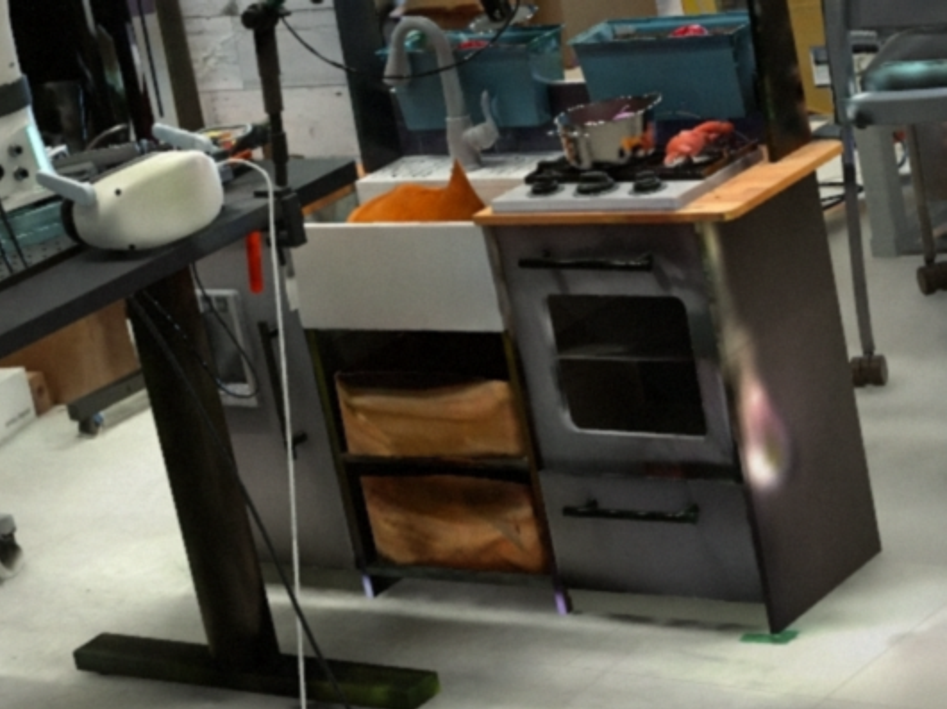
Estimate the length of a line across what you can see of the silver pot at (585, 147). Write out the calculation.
Actual span ≈ 12.1 cm
Edges: (561, 139), (655, 127)
Span in the image = √((655 - 561)² + (139 - 127)²) = 95 px
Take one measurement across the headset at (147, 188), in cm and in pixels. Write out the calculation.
Actual span ≈ 19.6 cm
Edges: (62, 223), (214, 162)
Span in the image = √((214 - 62)² + (223 - 162)²) = 164 px
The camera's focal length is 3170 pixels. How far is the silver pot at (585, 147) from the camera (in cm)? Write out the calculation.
Depth = focal length × actual span / span in the image = 3170 × 12.1 / 95 = 403.8 cm
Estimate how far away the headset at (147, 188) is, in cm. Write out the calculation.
Depth = focal length × actual span / span in the image = 3170 × 19.6 / 164 = 378.9 cm
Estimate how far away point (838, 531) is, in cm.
419.0
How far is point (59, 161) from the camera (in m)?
4.022
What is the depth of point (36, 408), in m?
5.781
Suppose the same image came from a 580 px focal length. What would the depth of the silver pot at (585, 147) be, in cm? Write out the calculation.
Depth = focal length × actual span / span in the image = 580 × 12.1 / 95 = 73.9 cm
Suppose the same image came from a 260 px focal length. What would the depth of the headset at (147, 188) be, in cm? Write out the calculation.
Depth = focal length × actual span / span in the image = 260 × 19.6 / 164 = 31.1 cm
